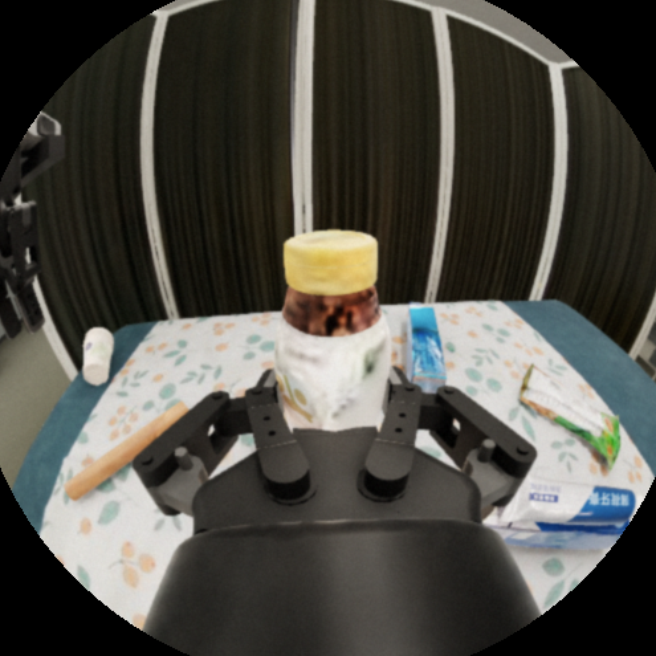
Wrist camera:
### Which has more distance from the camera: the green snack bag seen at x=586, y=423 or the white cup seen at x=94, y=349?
the white cup

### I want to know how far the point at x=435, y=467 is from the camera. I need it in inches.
2.4 in

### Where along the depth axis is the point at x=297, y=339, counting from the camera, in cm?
10.0 cm

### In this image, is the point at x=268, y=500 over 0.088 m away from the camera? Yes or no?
no

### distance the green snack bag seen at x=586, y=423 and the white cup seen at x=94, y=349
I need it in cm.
80.7 cm

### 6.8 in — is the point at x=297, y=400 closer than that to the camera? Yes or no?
yes

